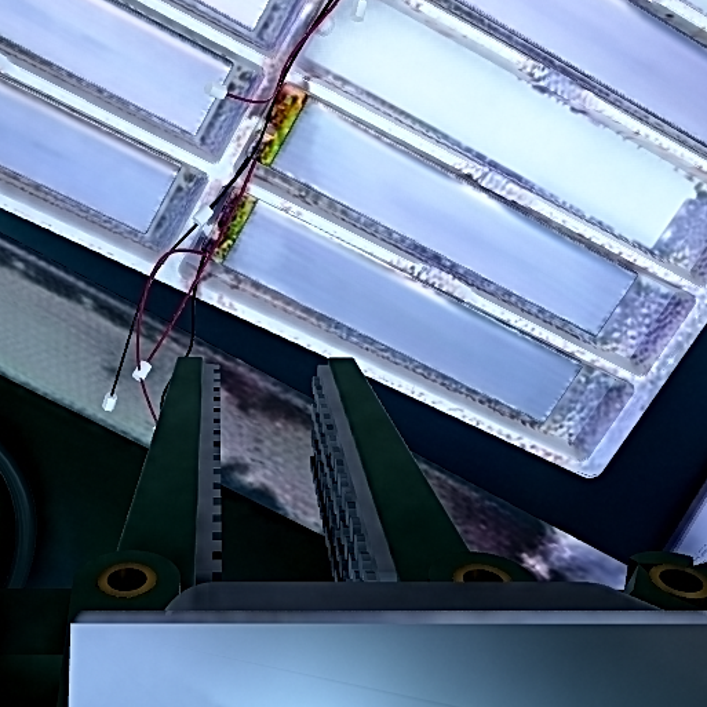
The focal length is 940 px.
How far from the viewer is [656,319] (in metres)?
0.320

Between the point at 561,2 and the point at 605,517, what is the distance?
185mm

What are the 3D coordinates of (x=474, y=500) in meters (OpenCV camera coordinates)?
(0.041, 0.050, 0.348)

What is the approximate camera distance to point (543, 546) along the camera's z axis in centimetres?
36.1

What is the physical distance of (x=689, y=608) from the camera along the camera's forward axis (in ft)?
0.329

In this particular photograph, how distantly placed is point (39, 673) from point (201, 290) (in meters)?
0.192

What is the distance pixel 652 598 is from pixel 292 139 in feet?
0.630

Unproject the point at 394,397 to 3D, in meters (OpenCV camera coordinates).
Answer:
(0.013, 0.014, 0.326)

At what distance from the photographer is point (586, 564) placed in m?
0.368

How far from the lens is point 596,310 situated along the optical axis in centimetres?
30.9

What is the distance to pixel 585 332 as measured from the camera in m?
0.317

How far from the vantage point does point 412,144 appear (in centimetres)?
27.2

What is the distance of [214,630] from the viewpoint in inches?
1.19

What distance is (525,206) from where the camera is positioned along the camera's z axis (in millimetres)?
289

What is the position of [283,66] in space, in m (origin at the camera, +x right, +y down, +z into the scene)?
(-0.019, -0.080, 0.255)
